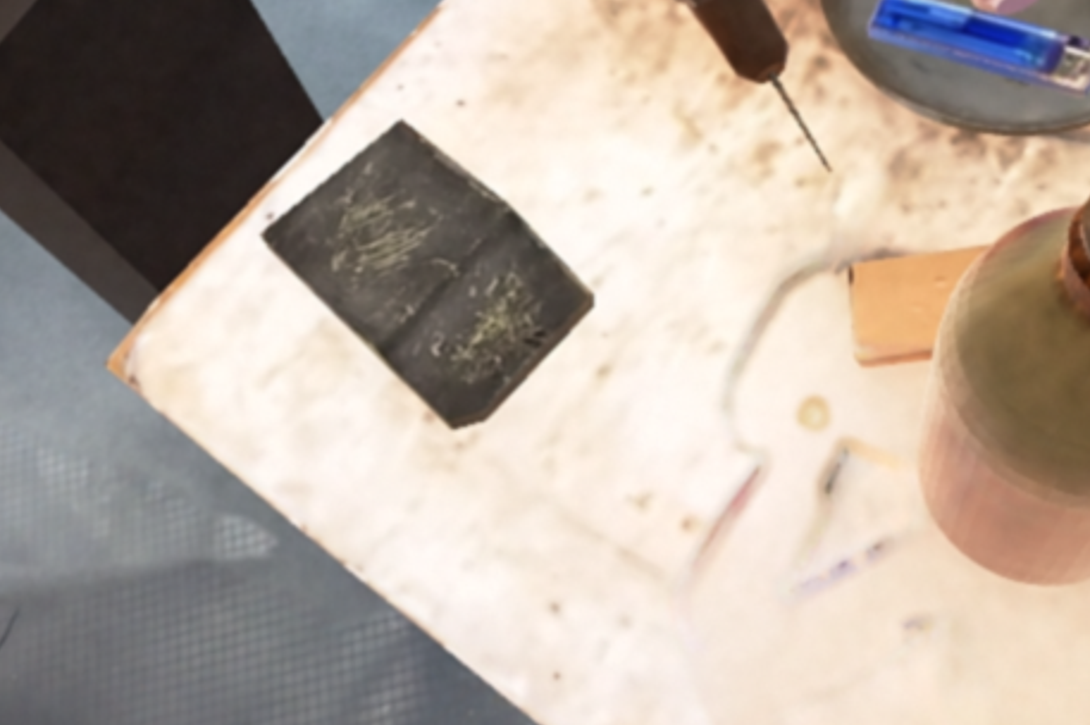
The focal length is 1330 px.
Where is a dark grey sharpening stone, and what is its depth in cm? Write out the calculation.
Location: (368, 222)
Edge pixels: (360, 339), (501, 198)
Apparent size = √((501 − 360)² + (339 − 198)²) = 199 px
Actual size ≈ 7.0 cm
Depth = focal length × actual size / apparent size = 1330 × 7.0 / 199 = 46.8 cm
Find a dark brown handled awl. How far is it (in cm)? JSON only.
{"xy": [745, 46], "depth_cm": 47.5}
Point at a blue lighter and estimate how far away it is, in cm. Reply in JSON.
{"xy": [1036, 46], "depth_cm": 46.2}
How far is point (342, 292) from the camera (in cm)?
46.2
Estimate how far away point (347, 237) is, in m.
0.472
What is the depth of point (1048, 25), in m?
0.476
